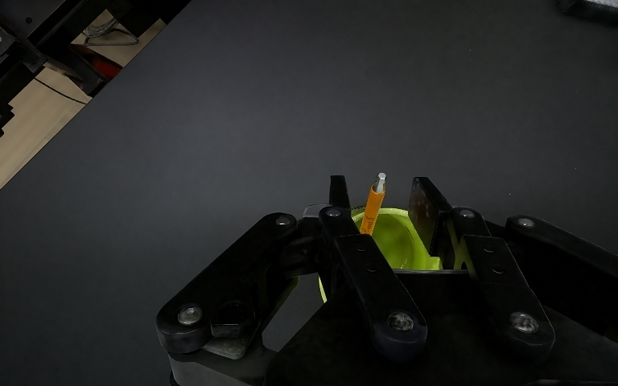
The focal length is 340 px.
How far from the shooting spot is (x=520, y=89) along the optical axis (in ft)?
1.006

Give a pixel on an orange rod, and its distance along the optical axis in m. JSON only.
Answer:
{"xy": [372, 200], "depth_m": 0.186}

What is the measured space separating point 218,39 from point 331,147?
142 mm

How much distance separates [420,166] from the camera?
1.012 feet

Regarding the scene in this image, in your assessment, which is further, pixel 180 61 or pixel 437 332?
pixel 180 61

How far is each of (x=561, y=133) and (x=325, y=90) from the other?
0.702ft

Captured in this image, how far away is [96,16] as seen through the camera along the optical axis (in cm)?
31.7

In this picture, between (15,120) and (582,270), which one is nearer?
(582,270)

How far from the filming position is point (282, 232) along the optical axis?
11.3 centimetres

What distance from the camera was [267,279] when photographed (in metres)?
0.123

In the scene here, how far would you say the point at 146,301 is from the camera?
31.4 centimetres

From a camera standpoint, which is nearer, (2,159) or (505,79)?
(505,79)

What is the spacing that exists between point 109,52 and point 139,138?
98.9 cm

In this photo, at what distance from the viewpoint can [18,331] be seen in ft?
1.037

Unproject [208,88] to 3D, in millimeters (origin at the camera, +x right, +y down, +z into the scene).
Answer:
(-91, -96, 313)

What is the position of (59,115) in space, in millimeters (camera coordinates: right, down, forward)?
(-793, -246, 1089)

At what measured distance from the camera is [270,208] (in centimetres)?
31.1

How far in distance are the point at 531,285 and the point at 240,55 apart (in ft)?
0.937
